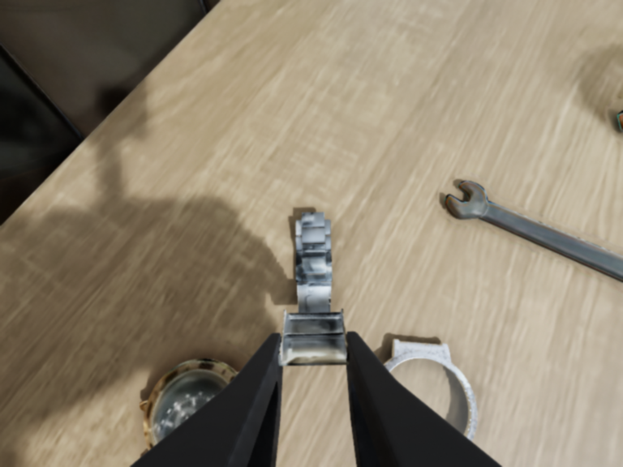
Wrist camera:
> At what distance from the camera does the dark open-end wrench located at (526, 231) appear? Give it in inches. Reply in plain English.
7.5 inches.
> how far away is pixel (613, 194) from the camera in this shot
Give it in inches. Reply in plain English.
Roughly 8.0 inches.
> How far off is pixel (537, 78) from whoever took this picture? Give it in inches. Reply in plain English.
About 9.2 inches from the camera.
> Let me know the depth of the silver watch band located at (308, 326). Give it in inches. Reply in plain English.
Looks like 4.7 inches.
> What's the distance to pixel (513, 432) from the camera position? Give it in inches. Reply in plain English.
Roughly 6.3 inches.
